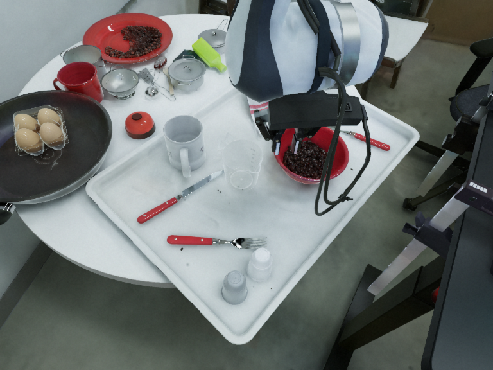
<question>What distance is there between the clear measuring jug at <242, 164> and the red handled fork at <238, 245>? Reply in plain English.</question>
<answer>A straight line from the clear measuring jug at <242, 164> to the red handled fork at <238, 245> would be 19.0 centimetres long.</answer>
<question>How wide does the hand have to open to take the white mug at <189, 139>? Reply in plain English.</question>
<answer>The span of the white mug at <189, 139> from edge to edge is 7.7 centimetres.</answer>
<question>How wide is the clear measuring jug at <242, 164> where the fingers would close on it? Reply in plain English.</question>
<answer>Side to side, the width of the clear measuring jug at <242, 164> is about 8.3 centimetres.</answer>
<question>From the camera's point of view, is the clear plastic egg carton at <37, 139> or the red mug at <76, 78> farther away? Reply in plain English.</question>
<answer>Of the red mug at <76, 78> and the clear plastic egg carton at <37, 139>, the camera is farther from the red mug.</answer>
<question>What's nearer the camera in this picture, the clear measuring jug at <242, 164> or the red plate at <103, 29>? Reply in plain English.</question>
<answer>Looking at the clear measuring jug at <242, 164> and the red plate at <103, 29>, the camera sits closer to the clear measuring jug.</answer>
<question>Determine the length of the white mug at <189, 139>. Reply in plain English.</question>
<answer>The estimated length of the white mug at <189, 139> is 12.3 centimetres.</answer>
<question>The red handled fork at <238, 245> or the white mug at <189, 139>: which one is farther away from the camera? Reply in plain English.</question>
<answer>Of the red handled fork at <238, 245> and the white mug at <189, 139>, the one farther from the camera is the white mug.</answer>
